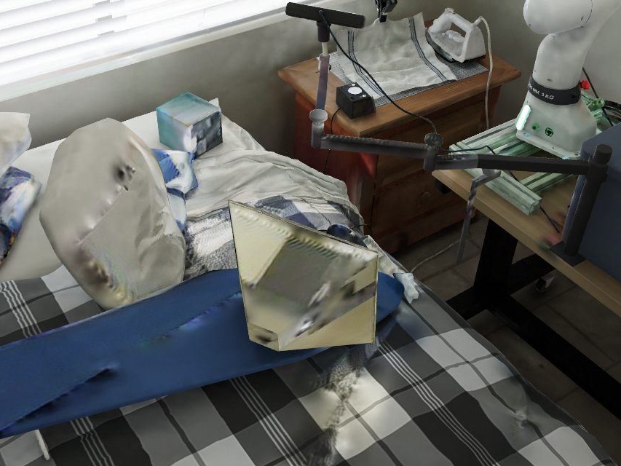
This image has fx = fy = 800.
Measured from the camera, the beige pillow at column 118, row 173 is 1.63m away.
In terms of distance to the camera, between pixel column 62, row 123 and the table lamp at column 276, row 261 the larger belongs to pixel column 62, row 123.
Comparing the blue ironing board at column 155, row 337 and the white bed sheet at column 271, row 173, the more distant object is the white bed sheet.
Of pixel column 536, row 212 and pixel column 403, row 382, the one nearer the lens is pixel column 403, row 382.
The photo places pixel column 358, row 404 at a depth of 1.51m.
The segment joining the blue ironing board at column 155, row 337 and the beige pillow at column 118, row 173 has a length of 0.35m.
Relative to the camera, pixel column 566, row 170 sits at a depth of 1.62m.
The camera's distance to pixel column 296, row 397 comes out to 1.52m.
